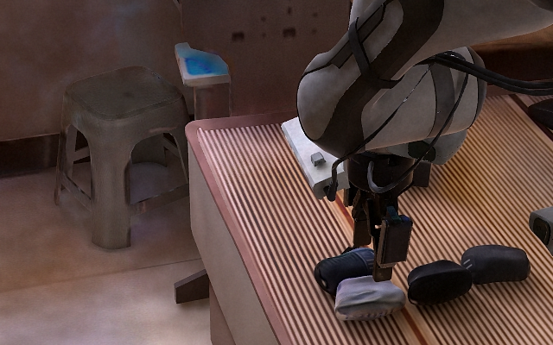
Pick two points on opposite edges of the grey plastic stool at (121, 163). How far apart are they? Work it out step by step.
True size ≈ 39.2 cm
Opposite edges: (121, 68), (121, 248)
Size in the image = 248 − 68 = 180 px
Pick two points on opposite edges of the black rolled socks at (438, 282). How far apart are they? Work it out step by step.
True size ≈ 5.2 cm
Opposite edges: (432, 262), (444, 302)
Size in the image = √((444 − 432)² + (302 − 262)²) = 42 px
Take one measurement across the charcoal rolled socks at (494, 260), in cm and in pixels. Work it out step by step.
True size ≈ 4.9 cm
Opposite edges: (493, 244), (496, 281)
Size in the image = √((496 − 493)² + (281 − 244)²) = 37 px
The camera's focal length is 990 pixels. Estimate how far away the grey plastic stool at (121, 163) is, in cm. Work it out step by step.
Distance = focal length × true size / size in the image = 990 × 39.2 / 180 = 215.6 cm
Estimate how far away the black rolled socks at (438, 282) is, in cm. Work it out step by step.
Distance = focal length × true size / size in the image = 990 × 5.2 / 42 = 122.6 cm
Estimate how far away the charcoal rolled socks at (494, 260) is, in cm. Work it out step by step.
Distance = focal length × true size / size in the image = 990 × 4.9 / 37 = 131.1 cm
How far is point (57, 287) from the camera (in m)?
1.97
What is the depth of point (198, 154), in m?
1.53
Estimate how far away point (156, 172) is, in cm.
234.3
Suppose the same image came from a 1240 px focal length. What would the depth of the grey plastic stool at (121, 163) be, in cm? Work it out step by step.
Distance = focal length × true size / size in the image = 1240 × 39.2 / 180 = 270.0 cm
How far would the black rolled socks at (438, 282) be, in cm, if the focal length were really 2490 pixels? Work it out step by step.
Distance = focal length × true size / size in the image = 2490 × 5.2 / 42 = 308.3 cm
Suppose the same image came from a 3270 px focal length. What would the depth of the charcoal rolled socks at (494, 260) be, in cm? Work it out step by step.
Distance = focal length × true size / size in the image = 3270 × 4.9 / 37 = 433.1 cm
